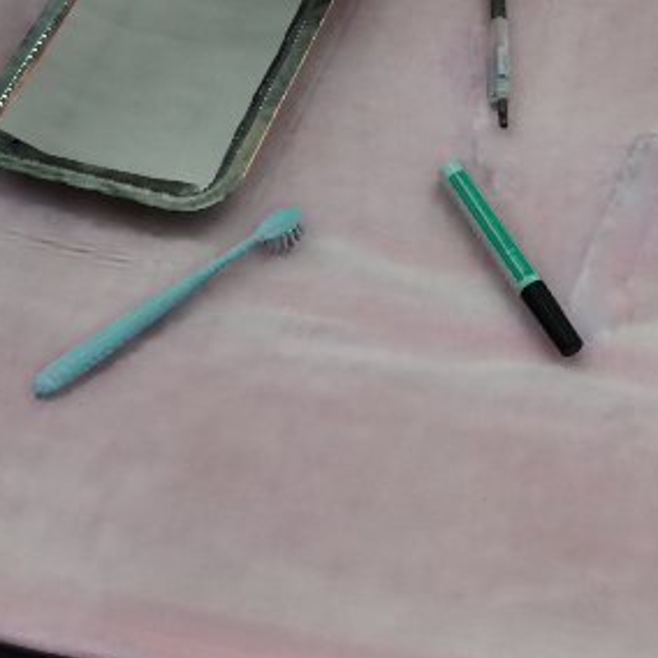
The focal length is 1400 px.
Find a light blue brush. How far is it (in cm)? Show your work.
Position in the image: (56, 378)
Edges: (32, 382), (300, 218)
Apparent span = √((300 - 32)² + (382 - 218)²) = 314 px
True span ≈ 18.0 cm
Distance = focal length × true span / apparent span = 1400 × 18.0 / 314 = 80.3 cm
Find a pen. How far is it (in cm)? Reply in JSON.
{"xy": [494, 59], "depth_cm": 88.7}
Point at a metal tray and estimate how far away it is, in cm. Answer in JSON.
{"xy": [232, 167], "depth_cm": 84.3}
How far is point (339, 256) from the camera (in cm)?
81.9
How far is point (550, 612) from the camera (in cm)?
67.9
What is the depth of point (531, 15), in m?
0.918
